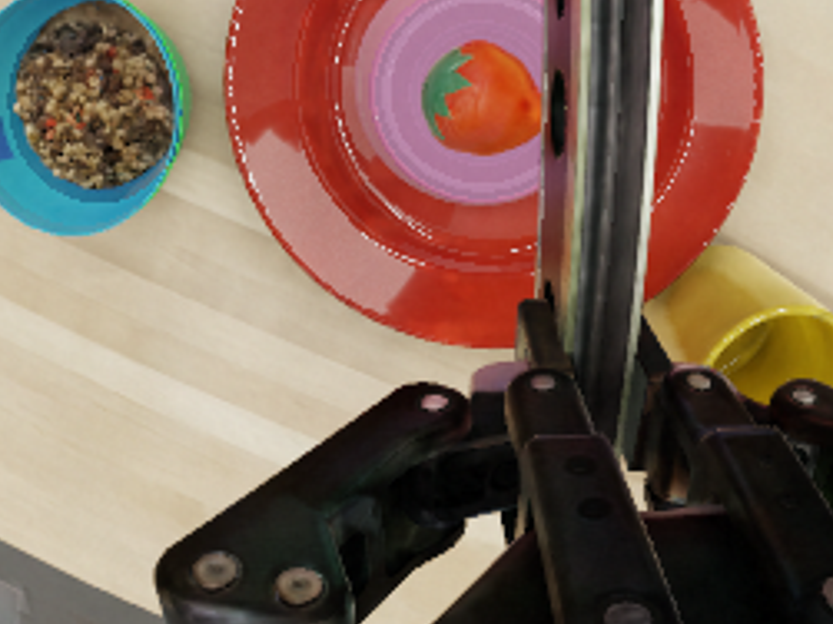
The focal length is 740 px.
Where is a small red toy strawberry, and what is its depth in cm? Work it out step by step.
Position in the image: (456, 104)
Opposite edges: (481, 40), (481, 155)
Span in the image = 155 - 40 = 115 px
Physical span ≈ 4.3 cm
Distance = focal length · physical span / span in the image = 740 · 4.3 / 115 = 27.7 cm
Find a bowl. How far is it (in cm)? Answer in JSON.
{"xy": [4, 147], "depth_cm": 34.0}
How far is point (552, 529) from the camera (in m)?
0.081
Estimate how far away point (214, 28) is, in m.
0.348
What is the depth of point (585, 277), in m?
0.132
